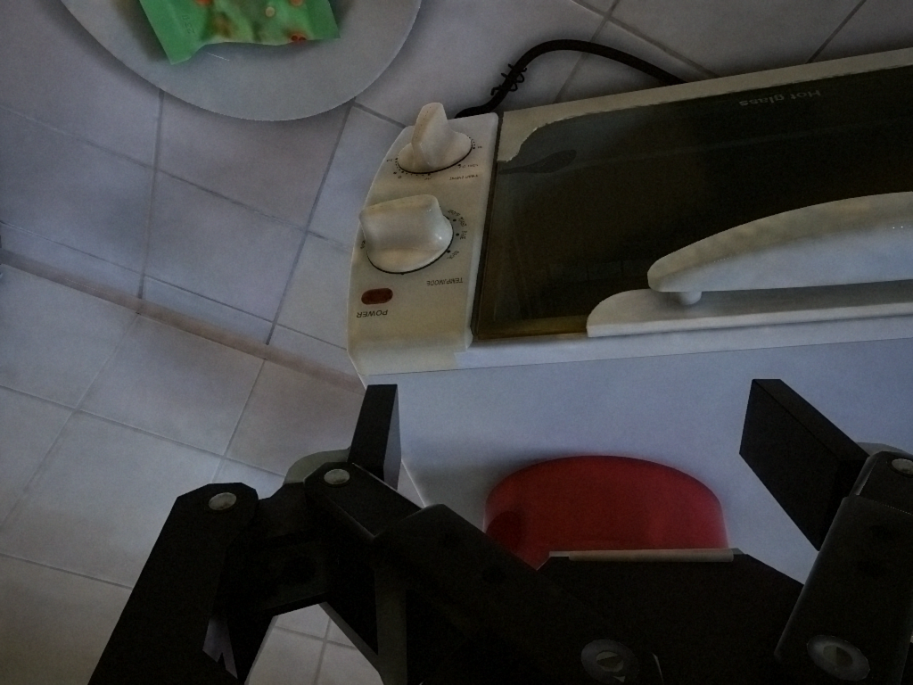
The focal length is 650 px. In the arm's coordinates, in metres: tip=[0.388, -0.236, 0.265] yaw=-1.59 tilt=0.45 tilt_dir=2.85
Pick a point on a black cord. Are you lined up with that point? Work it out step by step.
Black cord: at (556, 43)
Spot straight below the gripper: (562, 16)
Offset right in the picture ≈ -0.003 m
Offset up in the picture ≈ -0.013 m
Picture right, in the arm's axes = (cos(yaw), sin(yaw)) = (cos(-1.59), sin(-1.59)) = (-0.019, -1.000)
Picture up, in the arm's axes = (-sin(yaw), cos(yaw)) = (1.000, -0.019)
Move = offset right · picture right + offset up · picture up = -0.003 · (-0.019, -1.000) + (-0.013) · (1.000, -0.019) = (-0.013, 0.003) m
Goal = tip + move = (0.388, -0.236) + (-0.013, 0.003) = (0.375, -0.233) m
Distance to move = √((-0.013)² + 0.003²) = 0.013 m
Lined up (within 0.02 m)? 0.013 < 0.02, so yes
